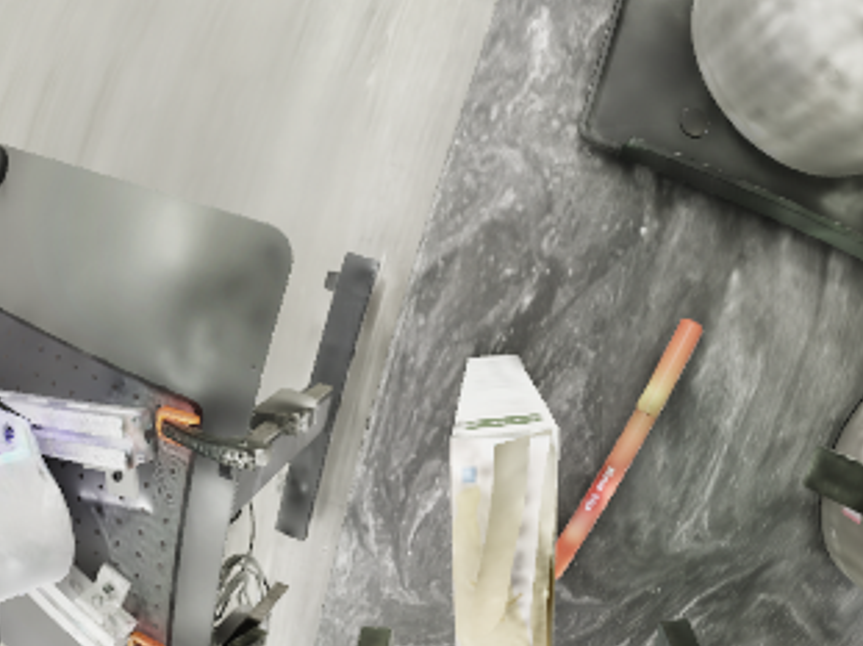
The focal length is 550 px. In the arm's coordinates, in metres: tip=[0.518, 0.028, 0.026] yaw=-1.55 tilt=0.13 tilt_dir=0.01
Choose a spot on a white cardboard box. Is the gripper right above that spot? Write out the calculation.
White cardboard box: pixel (514, 572)
Spot straight below the gripper: (522, 615)
Error right in the picture ≈ -0.003 m
Error up in the picture ≈ 0.014 m
Picture right, in the arm's axes = (cos(yaw), sin(yaw)) = (cos(-1.55), sin(-1.55)) = (0.021, -1.000)
Picture up, in the arm's axes = (-sin(yaw), cos(yaw)) = (1.000, 0.021)
Move = error right × picture right + error up × picture up = -0.003 × (0.021, -1.000) + 0.014 × (1.000, 0.021) = (0.014, 0.003) m
Target = tip + move = (0.518, 0.028) + (0.014, 0.003) = (0.532, 0.031) m
Length of the move = √(0.014² + 0.003²) = 0.014 m
Lined up (within 0.02 m)? 0.014 < 0.02, so yes
